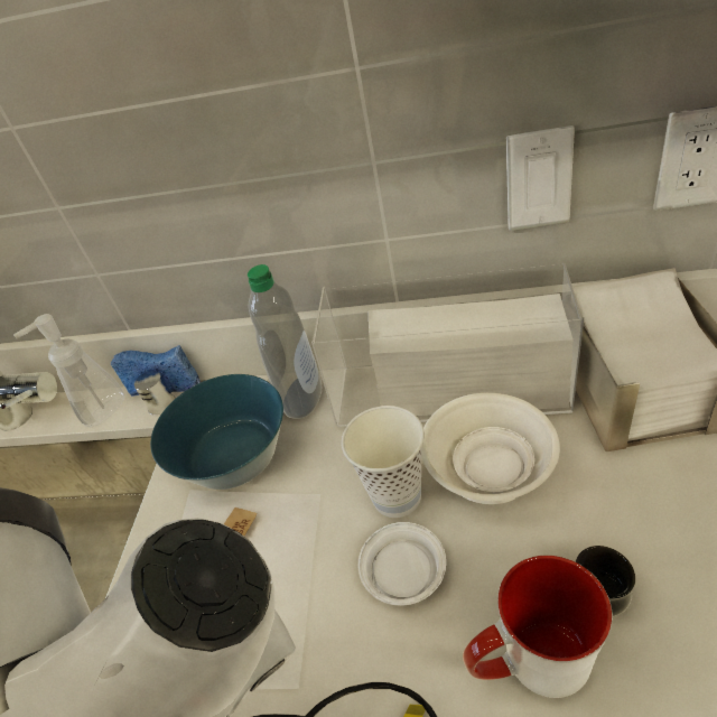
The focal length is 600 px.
The shallow round white dish located at (390, 567): more than 300 mm from the lens or not?
Options: Yes | No

Yes

The spot at (133, 680): more than 200 mm from the lens or not?
Options: No | Yes

Yes

The dish soap bottle located at (285, 365): more than 400 mm from the lens or not?
Options: No | Yes

Yes

The napkin holder located at (606, 400): more than 1400 mm from the lens or not?
Options: No | Yes

No

